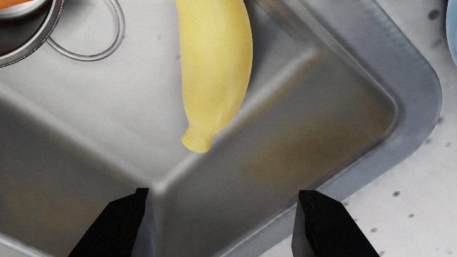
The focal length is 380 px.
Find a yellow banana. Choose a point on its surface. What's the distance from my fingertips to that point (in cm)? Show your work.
Where the fingertips would meet: at (224, 214), depth ~ 12.2 cm
Yellow banana: at (218, 23), depth ~ 15.2 cm
Ahead = object depth - fingertip depth = 15.2 - 12.2 = 3.0 cm
Right of the fingertips ~ -0.3 cm
Down from the fingertips ~ -7.0 cm
Total distance = sqrt(ahead**2 + right**2 + down**2) = sqrt(3.0**2 + (-0.3)**2 + (-7.0)**2) = 7.6 cm
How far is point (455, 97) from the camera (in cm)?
13.2
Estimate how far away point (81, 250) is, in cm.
9.4
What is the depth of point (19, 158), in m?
0.20
